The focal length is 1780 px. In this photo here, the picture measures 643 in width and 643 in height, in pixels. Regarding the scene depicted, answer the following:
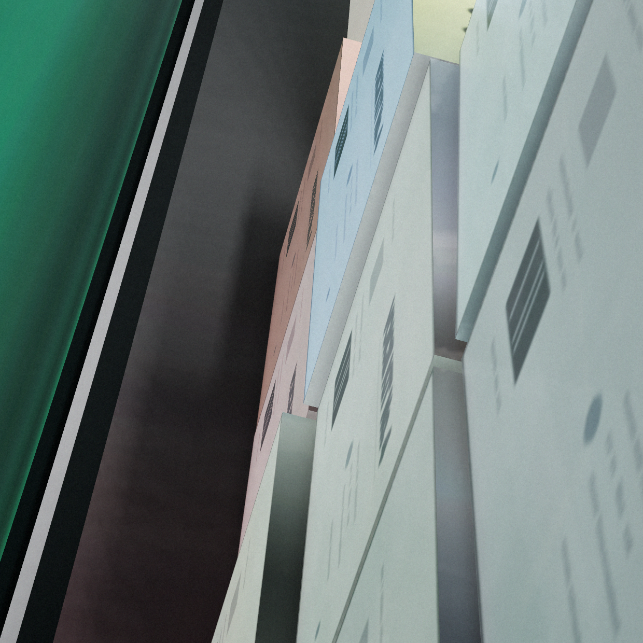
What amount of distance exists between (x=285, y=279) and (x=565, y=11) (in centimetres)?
44.0

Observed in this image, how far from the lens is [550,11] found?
31.1cm

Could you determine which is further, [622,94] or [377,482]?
[377,482]

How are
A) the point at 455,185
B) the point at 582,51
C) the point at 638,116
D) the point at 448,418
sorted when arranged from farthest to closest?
the point at 455,185
the point at 448,418
the point at 582,51
the point at 638,116

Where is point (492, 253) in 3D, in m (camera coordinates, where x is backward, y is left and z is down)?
(-0.310, -0.030, -0.012)

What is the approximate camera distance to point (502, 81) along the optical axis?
1.145 feet

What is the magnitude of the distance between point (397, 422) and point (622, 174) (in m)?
0.116

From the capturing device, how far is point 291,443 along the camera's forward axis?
1.584 feet

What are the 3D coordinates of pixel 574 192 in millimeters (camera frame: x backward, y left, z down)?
(-259, -37, -19)

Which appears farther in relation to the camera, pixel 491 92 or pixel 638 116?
pixel 491 92

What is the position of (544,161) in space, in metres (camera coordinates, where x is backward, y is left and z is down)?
(-0.285, -0.036, -0.026)

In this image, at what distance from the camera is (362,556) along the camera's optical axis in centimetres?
34.1

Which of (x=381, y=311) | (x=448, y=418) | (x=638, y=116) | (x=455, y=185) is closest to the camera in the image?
(x=638, y=116)

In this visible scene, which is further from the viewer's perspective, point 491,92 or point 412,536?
point 491,92

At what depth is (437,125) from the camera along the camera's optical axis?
40.7cm

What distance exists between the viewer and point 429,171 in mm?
388

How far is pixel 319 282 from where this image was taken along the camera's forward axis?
1.762 feet

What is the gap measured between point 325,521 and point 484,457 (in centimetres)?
14.1

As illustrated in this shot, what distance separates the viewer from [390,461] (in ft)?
1.106

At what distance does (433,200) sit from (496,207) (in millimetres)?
60

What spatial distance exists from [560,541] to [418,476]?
8.2 cm

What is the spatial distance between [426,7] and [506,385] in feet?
0.734

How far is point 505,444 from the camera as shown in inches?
10.35
